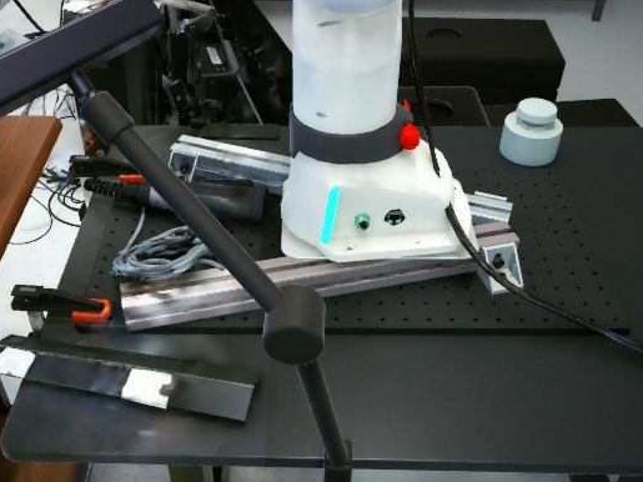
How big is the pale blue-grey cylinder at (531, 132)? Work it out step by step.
Actual size ≈ 9.5 cm
Edge pixels: (525, 164), (539, 98)
Size in the image = sqrt((539 - 525)^2 + (164 - 98)^2) = 67 px
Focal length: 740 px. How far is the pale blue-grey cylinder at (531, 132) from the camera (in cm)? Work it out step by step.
Distance from the camera = focal length * actual size / size in the image = 740 * 9.5 / 67 = 104.9 cm
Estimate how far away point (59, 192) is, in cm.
224.5
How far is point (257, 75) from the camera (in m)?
2.15
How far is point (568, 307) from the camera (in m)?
0.83
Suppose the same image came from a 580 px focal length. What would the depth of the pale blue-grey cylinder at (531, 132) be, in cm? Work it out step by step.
Distance from the camera = focal length * actual size / size in the image = 580 * 9.5 / 67 = 82.2 cm
